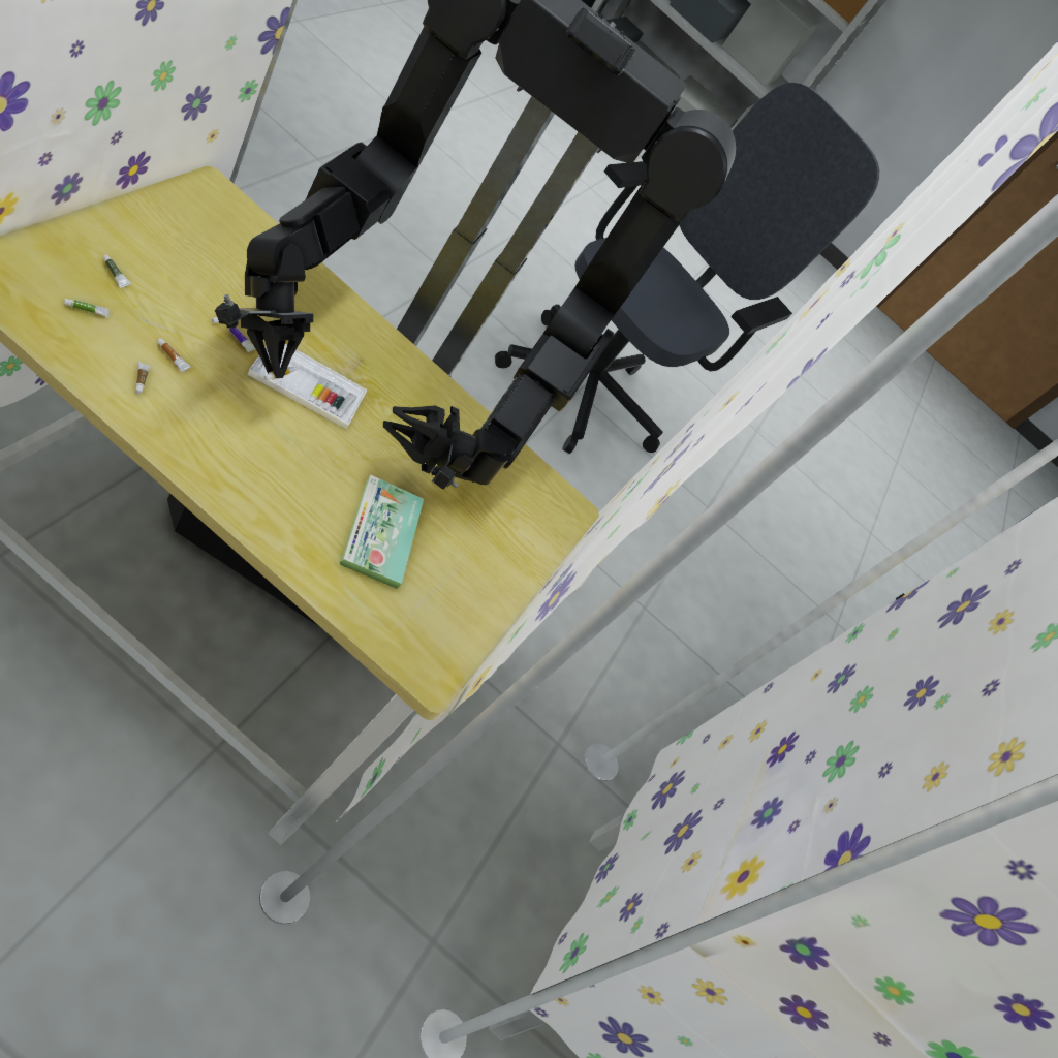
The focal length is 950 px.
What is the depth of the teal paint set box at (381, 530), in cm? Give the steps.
True span ≈ 10.2 cm
Opposite edges: (352, 521), (412, 541)
Span in pixels = √((412 − 352)² + (541 − 521)²) = 63 px
Depth = focal length × true span / span in pixels = 950 × 10.2 / 63 = 153.8 cm
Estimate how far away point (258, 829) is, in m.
1.916
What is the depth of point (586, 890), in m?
2.212
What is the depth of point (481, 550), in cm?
161.6
